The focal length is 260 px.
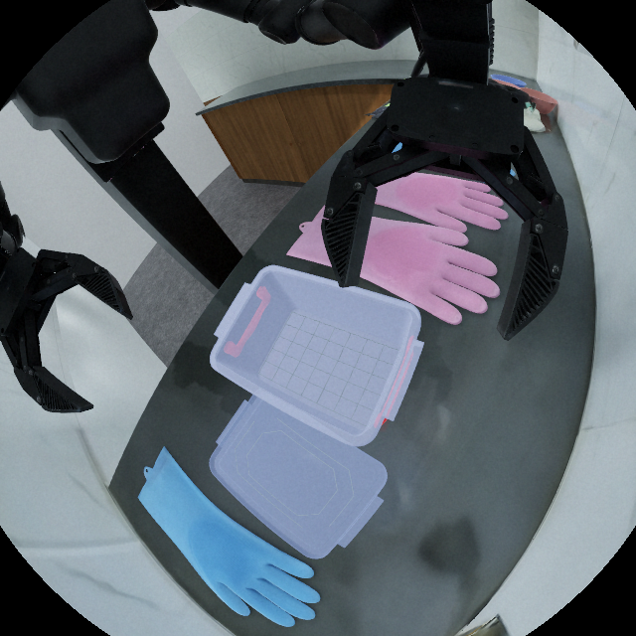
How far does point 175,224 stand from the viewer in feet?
1.98

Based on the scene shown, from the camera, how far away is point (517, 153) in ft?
0.29

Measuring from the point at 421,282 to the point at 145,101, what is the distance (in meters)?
0.55

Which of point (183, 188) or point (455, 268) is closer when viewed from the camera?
point (455, 268)

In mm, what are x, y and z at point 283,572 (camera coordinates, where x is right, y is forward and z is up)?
(-42, 208, -310)

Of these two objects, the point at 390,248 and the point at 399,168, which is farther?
the point at 390,248

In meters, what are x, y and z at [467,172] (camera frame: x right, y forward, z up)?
(0.100, 0.136, 0.097)

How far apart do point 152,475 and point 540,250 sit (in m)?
0.53

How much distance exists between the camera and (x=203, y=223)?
2.232ft

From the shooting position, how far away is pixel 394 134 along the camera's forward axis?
0.12 meters

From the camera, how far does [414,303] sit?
321 mm

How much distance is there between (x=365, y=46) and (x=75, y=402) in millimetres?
425

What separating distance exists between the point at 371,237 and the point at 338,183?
0.25 meters

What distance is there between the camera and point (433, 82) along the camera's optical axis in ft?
0.32

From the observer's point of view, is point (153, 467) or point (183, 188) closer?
point (153, 467)

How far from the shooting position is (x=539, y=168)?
0.316ft

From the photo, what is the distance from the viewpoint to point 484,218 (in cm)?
34.0
